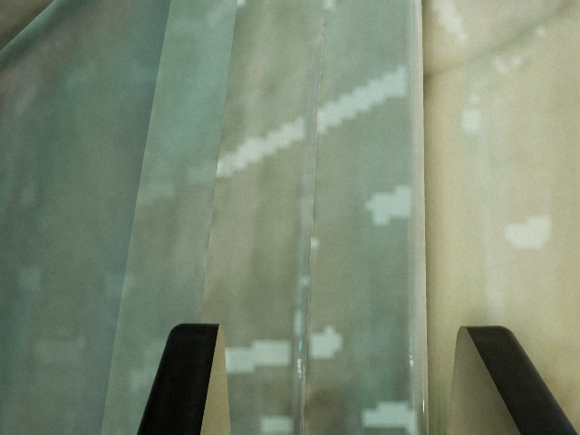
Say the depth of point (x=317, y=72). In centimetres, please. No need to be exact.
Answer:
13 centimetres
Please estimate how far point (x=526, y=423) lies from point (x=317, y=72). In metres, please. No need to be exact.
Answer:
0.08 metres
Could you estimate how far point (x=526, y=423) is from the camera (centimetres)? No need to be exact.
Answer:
7 centimetres
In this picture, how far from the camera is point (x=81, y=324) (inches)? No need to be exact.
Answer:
6 inches
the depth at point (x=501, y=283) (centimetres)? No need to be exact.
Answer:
11 centimetres
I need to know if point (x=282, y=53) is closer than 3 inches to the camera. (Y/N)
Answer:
N
